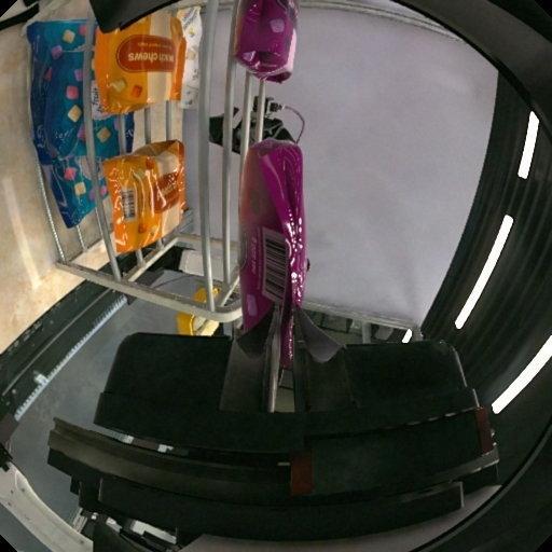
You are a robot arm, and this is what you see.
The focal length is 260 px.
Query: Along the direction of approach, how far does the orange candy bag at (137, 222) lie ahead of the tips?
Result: 16.0 cm
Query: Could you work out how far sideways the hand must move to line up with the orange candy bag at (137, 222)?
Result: 19.0 cm left
